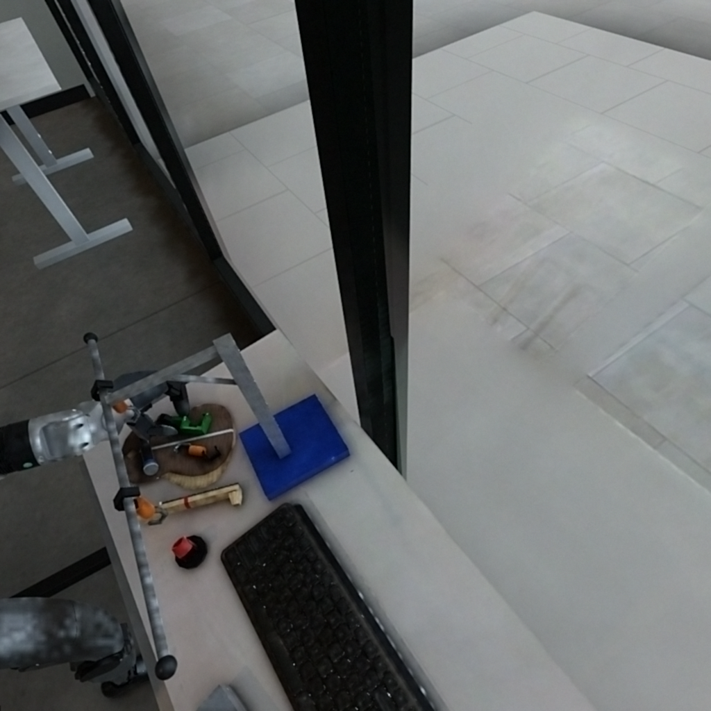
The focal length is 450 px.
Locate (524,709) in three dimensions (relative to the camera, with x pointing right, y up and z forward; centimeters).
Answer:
(18.8, -39.5, 49.9)

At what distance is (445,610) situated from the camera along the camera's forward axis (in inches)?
22.23

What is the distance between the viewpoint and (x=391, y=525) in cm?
63.4

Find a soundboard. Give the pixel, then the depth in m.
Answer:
(219,472), 0.707 m

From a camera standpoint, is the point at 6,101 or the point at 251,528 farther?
the point at 6,101

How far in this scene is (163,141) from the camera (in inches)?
61.37

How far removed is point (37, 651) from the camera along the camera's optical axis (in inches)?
27.66

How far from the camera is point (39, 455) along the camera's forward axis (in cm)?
53.9

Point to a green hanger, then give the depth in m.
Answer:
[207, 416], 0.750 m

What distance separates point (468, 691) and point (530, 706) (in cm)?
6.8

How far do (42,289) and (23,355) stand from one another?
0.430 m

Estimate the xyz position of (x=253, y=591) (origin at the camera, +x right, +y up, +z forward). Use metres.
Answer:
(-0.135, -0.311, 0.592)

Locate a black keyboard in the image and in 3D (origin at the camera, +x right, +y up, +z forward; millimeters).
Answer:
[344,671], at (-13, -370, 526)

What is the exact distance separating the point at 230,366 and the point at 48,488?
146.8 centimetres

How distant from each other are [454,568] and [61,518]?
1436mm

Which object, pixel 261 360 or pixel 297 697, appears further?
pixel 261 360

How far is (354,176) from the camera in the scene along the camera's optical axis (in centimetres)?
43.5

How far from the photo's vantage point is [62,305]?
211.9 cm

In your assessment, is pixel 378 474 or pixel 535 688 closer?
pixel 535 688

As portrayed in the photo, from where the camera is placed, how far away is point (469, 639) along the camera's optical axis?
0.544 meters
